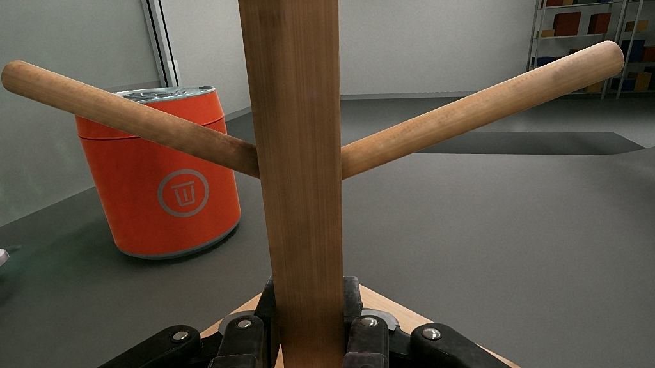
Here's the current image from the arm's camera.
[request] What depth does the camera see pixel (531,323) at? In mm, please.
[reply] 322
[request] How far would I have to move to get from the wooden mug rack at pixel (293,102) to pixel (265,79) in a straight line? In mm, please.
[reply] 9
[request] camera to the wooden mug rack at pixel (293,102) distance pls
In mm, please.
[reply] 92
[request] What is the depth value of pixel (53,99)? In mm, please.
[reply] 101
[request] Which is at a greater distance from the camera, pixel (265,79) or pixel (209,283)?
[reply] pixel (209,283)
